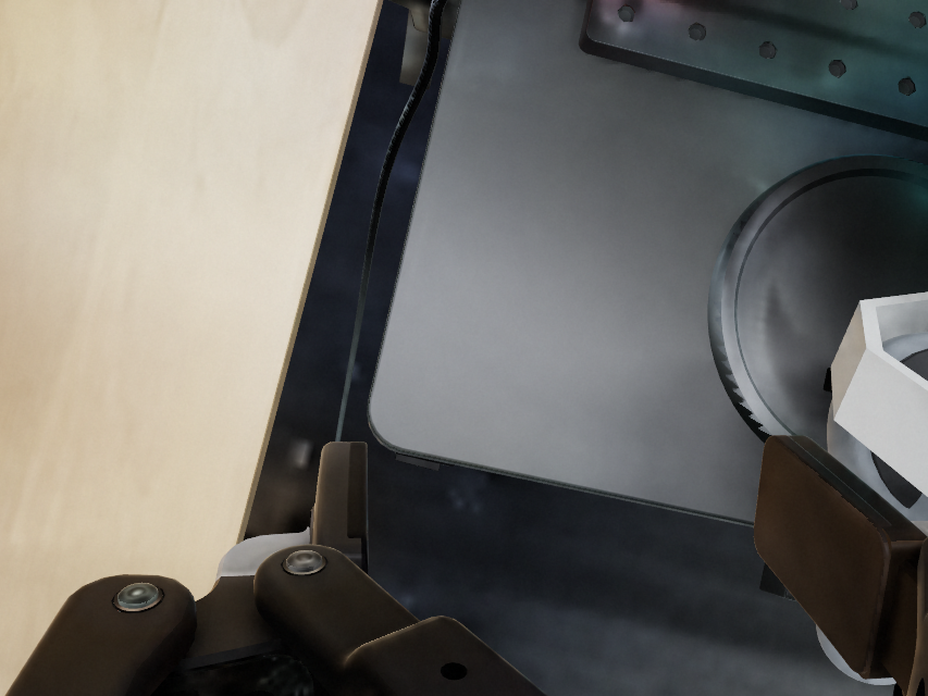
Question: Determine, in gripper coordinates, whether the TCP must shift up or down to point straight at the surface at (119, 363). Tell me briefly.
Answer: Shift down.

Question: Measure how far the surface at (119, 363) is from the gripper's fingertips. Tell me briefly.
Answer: The surface at (119, 363) sits 7.7 inches from the gripper's fingertips.

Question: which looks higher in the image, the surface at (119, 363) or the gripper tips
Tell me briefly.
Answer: In the image, the surface at (119, 363) appears higher than the gripper tips.

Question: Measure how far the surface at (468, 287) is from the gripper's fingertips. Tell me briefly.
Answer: The surface at (468, 287) sits 6.1 inches from the gripper's fingertips.

